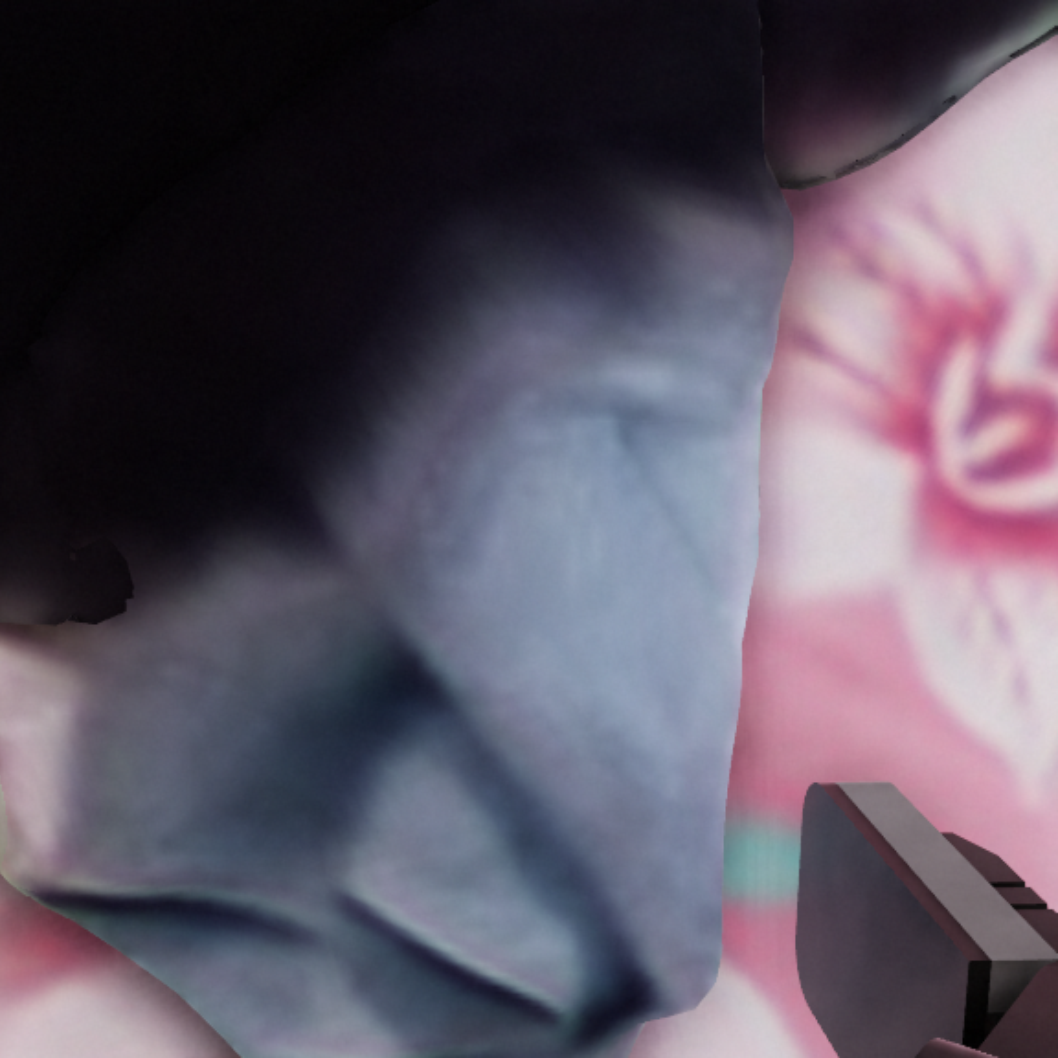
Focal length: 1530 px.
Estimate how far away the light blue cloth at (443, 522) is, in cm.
15.5
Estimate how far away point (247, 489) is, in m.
0.153
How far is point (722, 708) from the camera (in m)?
0.153
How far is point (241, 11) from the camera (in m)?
0.138
